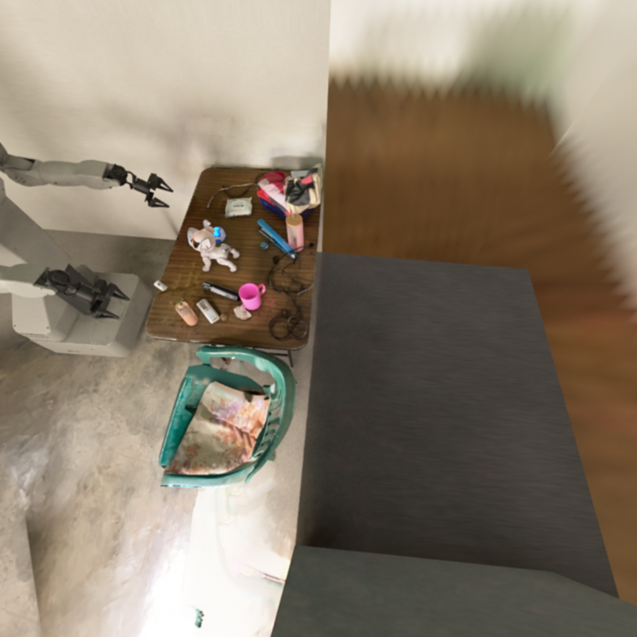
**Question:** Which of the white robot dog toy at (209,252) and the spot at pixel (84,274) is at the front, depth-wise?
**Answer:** white robot dog toy at (209,252)

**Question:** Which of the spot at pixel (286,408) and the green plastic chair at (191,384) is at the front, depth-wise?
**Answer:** spot at pixel (286,408)

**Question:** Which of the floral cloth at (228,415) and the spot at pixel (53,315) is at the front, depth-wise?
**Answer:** floral cloth at (228,415)

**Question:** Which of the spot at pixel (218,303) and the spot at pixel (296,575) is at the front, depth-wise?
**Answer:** spot at pixel (296,575)

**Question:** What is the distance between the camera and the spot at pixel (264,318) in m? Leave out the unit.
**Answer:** 1.35

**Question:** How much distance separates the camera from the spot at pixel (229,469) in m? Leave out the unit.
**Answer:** 1.23

